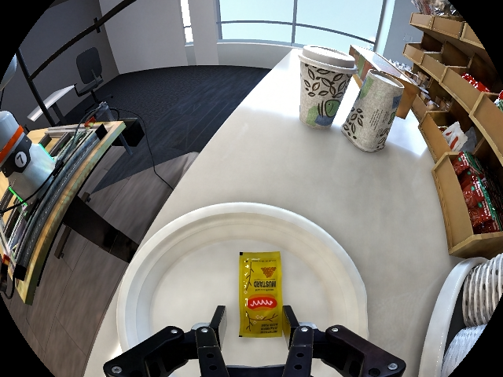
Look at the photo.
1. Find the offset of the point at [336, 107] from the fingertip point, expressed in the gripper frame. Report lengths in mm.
129 millimetres right / 244 millimetres up / 81 millimetres forward
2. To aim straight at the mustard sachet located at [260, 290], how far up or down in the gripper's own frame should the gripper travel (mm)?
20 millimetres up
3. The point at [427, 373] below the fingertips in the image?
yes
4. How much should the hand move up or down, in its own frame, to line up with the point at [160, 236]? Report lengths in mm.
64 millimetres up
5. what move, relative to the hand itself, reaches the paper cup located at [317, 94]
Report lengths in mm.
92 millimetres right / 251 millimetres up / 61 millimetres forward
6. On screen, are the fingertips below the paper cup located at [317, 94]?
yes
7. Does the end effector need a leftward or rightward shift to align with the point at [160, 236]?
left
